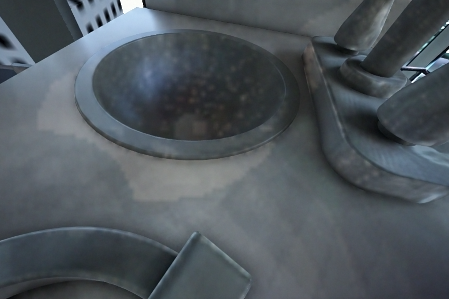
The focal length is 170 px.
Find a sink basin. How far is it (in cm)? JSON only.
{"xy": [213, 82], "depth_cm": 20.2}
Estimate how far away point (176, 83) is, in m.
0.199
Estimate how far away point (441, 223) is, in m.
0.077
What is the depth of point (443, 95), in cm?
6.4
